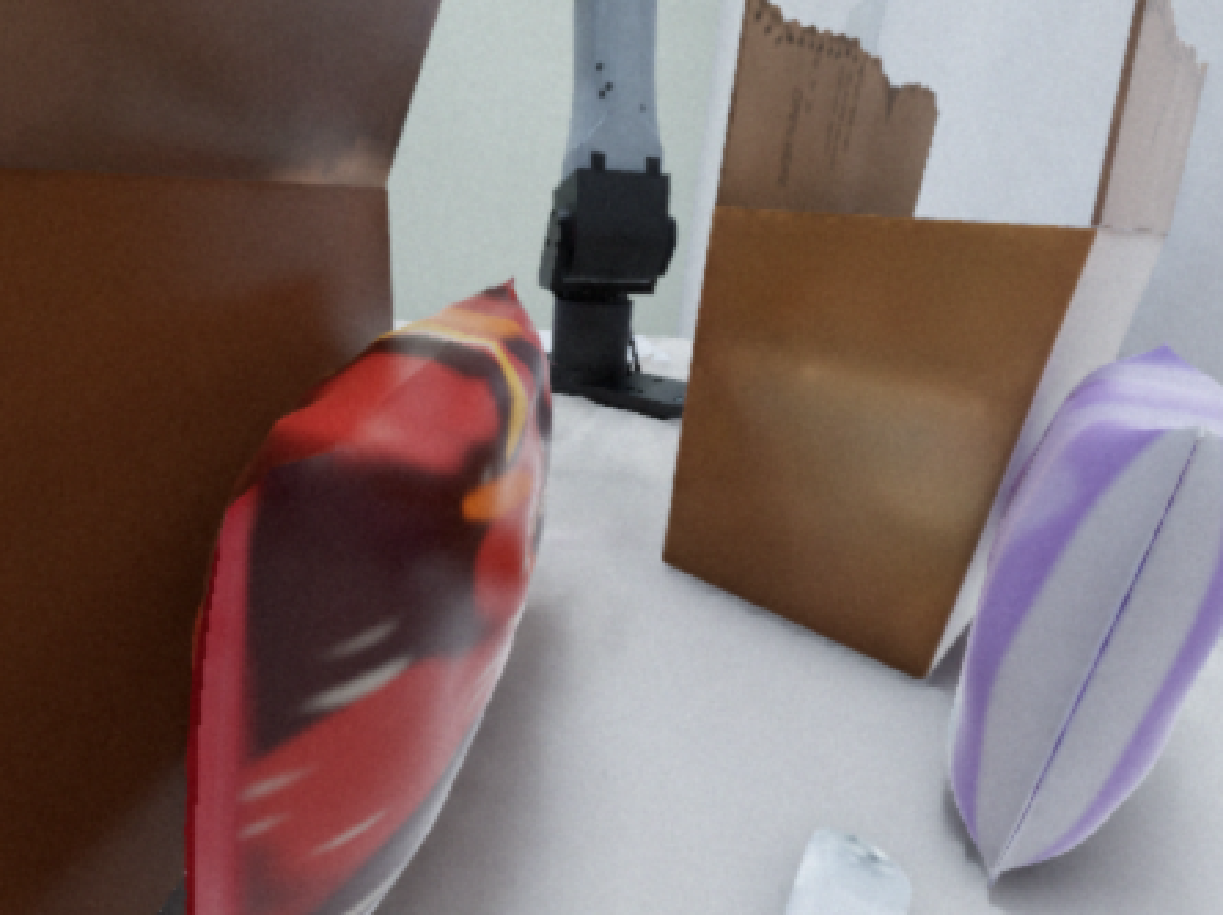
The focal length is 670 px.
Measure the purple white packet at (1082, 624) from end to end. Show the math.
Physical span ≈ 13.0 cm
Edges: (972, 837), (1211, 379)
Span in pixels = √((1211 − 972)² + (837 − 379)²) = 517 px
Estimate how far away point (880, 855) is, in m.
0.142
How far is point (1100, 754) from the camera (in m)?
0.137
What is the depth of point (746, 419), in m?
0.241
